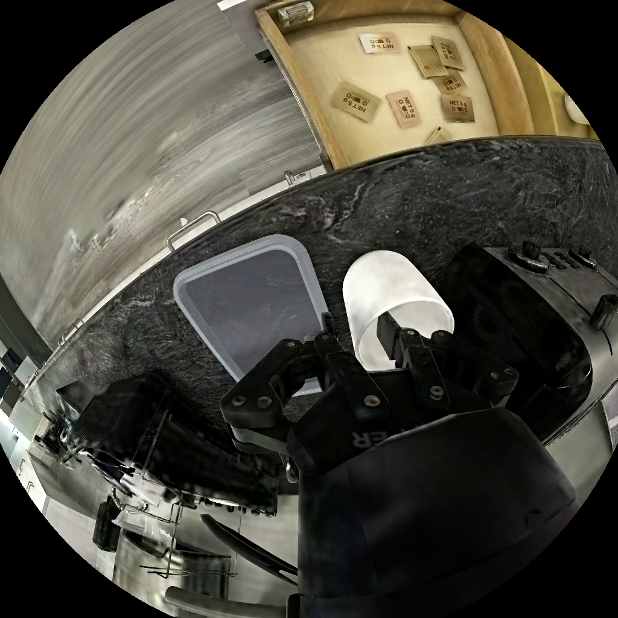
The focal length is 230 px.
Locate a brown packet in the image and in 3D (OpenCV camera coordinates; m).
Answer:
[428, 74], at (0.176, -0.346, 0.182)

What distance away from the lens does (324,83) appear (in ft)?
0.699

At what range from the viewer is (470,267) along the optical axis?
0.594 ft

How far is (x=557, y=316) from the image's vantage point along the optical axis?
0.309 ft

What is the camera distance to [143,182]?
0.854 metres

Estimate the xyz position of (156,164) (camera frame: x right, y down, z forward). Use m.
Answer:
(-0.749, -0.710, 0.810)

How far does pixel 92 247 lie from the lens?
40.37 inches

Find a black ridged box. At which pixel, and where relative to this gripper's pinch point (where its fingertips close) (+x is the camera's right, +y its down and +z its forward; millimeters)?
(118, 430), offset (-287, 151, 31)

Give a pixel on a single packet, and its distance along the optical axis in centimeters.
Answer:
(352, 99), 22.6 centimeters

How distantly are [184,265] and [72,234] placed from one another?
1.751 m

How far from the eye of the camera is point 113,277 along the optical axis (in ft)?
3.821

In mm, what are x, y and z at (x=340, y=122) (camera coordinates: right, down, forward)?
(44, -262, 250)

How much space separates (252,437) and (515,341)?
17.7 centimetres

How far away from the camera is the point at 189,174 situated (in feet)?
2.836

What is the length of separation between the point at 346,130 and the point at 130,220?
1290mm

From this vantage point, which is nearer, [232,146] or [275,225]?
[275,225]

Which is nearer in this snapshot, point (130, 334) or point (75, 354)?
point (130, 334)

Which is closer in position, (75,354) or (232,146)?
(75,354)

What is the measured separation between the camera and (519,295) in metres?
0.126
